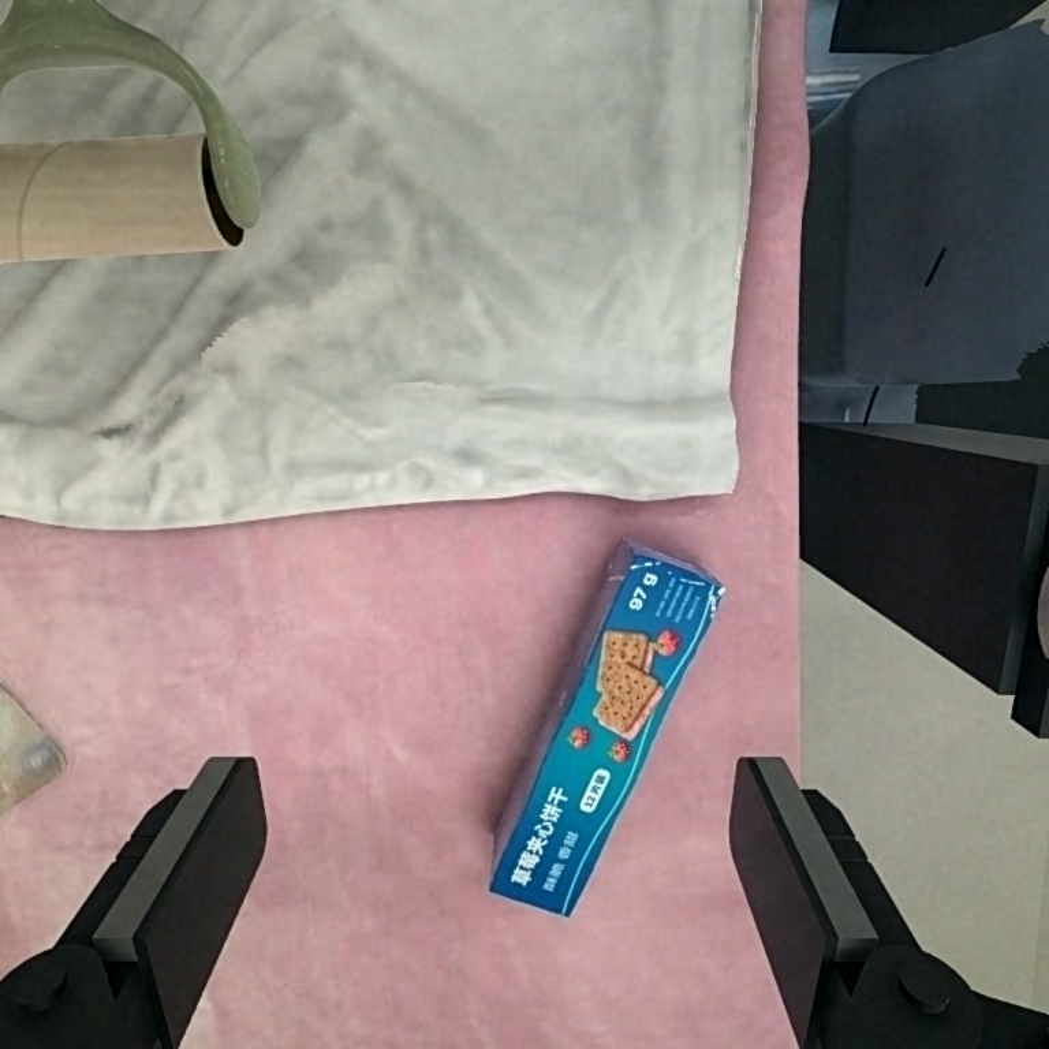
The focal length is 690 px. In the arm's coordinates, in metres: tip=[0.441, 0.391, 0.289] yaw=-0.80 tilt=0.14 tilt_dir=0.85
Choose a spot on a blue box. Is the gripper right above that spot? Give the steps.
Blue box: pixel (592, 712)
Going straight down, the gripper lands at: (521, 507)
Gap right in the image ~ 0.039 m
Gap up in the image ~ -0.103 m
Image right, in the arm's axes = (cos(yaw), sin(yaw)) = (cos(-0.80), sin(-0.80)) = (0.697, -0.717)
Image up, in the arm's axes = (-sin(yaw), cos(yaw)) = (0.717, 0.697)
Move = gap right * image right + gap up * image up = 0.039 * (0.697, -0.717) + (-0.103) * (0.717, 0.697) = (-0.047, -0.100) m
New position = tip + move = (0.441, 0.391) + (-0.047, -0.100) = (0.394, 0.291) m
Length of the move = sqrt((-0.047)**2 + (-0.100)**2) = 0.110 m
Lined up (within 0.02 m)? 0.110 >= 0.02, so no
